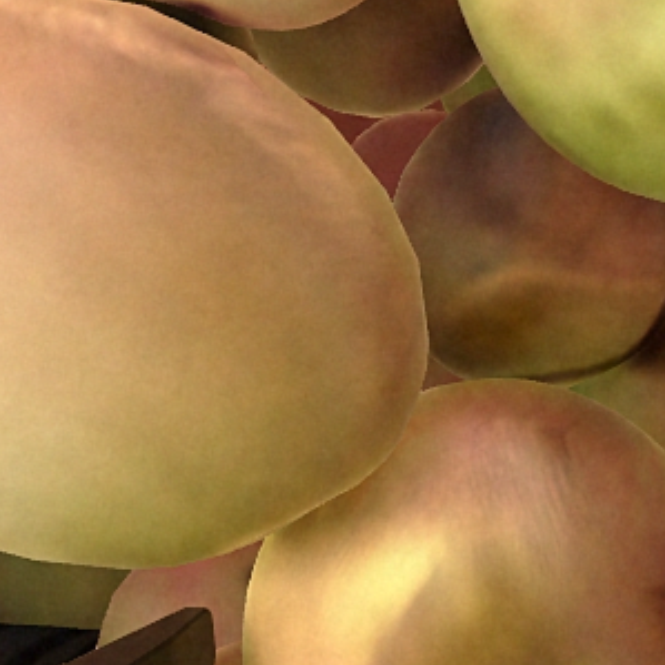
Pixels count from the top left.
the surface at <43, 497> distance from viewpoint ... 0.068 metres
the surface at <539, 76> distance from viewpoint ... 0.089 metres
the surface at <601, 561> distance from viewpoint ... 0.078 metres
